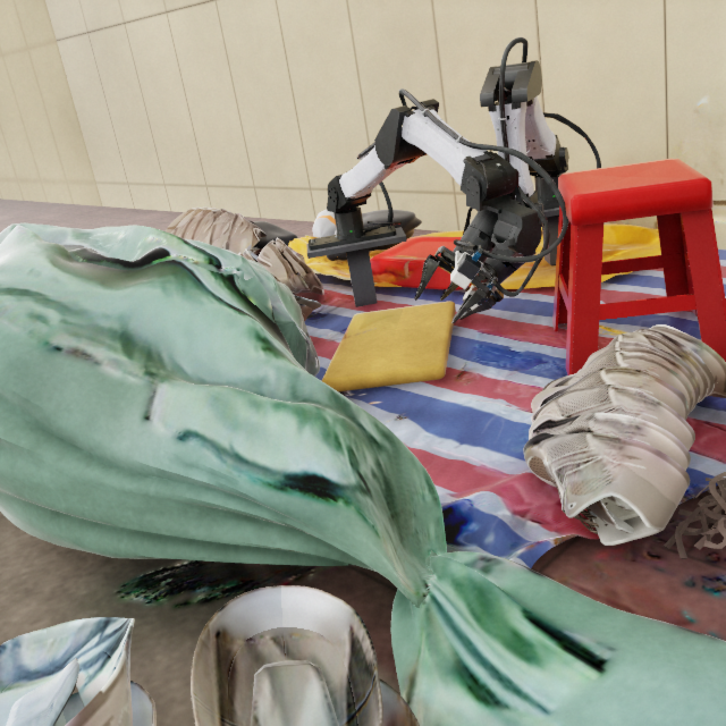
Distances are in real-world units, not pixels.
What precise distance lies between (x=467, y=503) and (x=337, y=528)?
276 mm

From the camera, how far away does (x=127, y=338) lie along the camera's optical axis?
1.01 m

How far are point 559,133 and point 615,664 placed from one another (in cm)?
160.3

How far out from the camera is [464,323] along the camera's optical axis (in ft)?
5.51

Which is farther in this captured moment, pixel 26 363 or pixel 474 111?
pixel 474 111

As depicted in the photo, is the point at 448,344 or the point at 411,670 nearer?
the point at 411,670

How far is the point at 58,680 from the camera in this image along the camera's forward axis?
2.081ft

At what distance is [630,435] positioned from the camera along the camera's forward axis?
0.89m

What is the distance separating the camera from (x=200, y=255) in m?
1.19

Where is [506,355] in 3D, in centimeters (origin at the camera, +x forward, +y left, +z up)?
(150.0, -26.3, 1.3)

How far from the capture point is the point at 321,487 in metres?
0.84

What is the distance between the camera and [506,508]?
1.02 metres

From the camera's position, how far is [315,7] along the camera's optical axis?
2496 millimetres

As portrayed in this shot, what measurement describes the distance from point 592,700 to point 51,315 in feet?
2.42

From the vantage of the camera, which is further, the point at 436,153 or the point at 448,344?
the point at 448,344

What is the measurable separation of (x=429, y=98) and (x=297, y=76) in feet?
1.86

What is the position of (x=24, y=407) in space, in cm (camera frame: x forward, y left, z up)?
(93.2, 38.5, -5.1)
